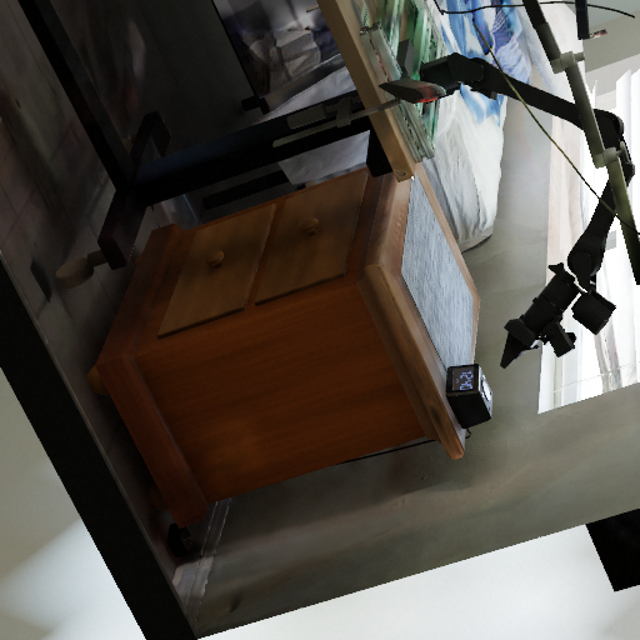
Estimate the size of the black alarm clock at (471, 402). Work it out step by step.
Real span: about 12.5 cm
Endpoints: (456, 366), (481, 423)
Span in pixels = sqrt((481 - 456)^2 + (423 - 366)^2) = 62 px
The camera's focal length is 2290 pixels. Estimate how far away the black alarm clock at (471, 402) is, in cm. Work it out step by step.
Depth = focal length * real span / span in pixels = 2290 * 12.5 / 62 = 461.7 cm
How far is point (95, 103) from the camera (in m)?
4.481
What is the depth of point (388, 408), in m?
4.319
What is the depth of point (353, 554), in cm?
429.1
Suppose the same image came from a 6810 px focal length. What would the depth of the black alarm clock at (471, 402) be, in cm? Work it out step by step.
Depth = focal length * real span / span in pixels = 6810 * 12.5 / 62 = 1373.0 cm
